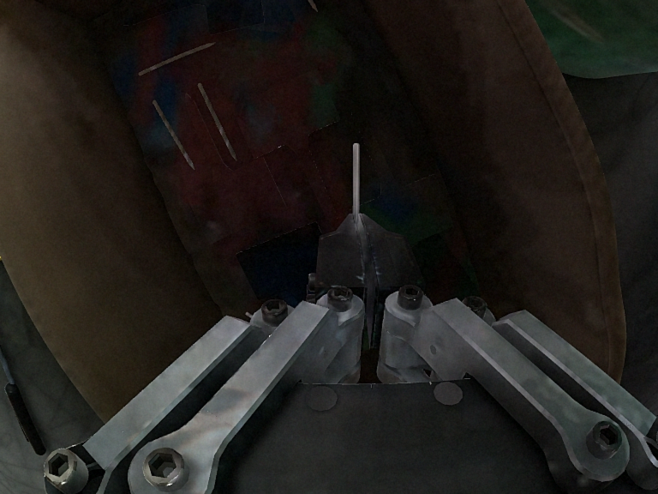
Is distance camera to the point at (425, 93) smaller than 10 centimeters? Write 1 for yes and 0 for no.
0

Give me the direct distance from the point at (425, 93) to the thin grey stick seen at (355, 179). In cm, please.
9.0

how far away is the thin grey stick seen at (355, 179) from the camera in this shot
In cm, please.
12.5

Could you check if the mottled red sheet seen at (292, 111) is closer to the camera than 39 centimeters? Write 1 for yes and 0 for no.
1

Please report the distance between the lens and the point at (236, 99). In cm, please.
20.4

